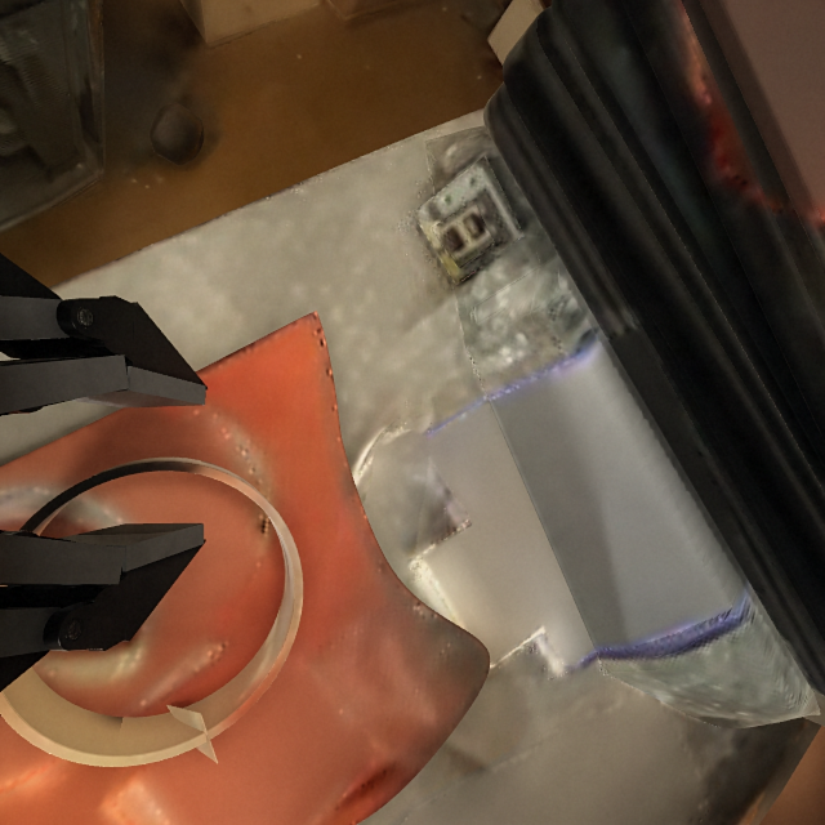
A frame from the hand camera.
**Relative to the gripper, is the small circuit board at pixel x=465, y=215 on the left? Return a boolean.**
false

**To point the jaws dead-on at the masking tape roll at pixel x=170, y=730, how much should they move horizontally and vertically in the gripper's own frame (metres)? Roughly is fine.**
left: 0.01 meters, down: 0.10 meters

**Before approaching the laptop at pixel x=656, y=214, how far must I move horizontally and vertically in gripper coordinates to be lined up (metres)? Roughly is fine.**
right: 0.16 meters, up: 0.09 meters

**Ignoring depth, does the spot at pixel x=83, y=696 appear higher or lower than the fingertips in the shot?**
lower

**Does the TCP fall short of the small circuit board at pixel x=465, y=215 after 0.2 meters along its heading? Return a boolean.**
false

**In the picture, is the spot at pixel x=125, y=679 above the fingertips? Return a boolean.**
false

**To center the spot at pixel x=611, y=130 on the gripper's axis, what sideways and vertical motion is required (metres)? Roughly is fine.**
right: 0.15 meters, up: 0.12 meters

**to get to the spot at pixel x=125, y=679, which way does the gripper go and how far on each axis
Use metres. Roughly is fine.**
left: 0.03 meters, down: 0.08 meters, forward: 0.03 meters

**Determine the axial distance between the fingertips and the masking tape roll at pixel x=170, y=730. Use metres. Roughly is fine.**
0.03 meters

